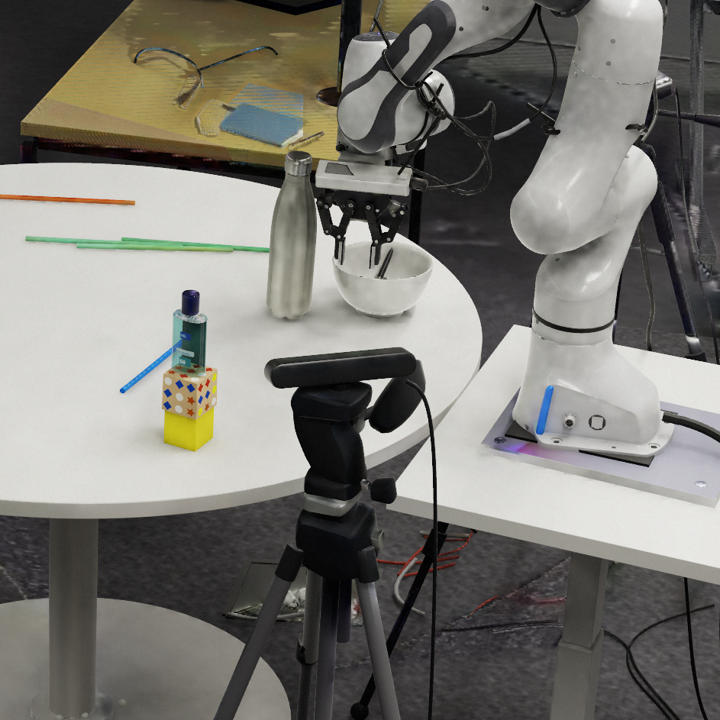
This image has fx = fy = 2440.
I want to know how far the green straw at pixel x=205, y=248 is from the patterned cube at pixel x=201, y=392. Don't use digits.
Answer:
Sixty-eight centimetres.
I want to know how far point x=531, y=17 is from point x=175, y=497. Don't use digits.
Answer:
Eighty centimetres.
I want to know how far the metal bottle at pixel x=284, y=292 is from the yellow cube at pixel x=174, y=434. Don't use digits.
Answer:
Forty-four centimetres.
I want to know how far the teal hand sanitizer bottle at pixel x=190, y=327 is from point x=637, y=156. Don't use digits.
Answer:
Sixty-four centimetres.
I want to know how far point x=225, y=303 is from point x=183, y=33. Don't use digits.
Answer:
One hundred thirty centimetres.
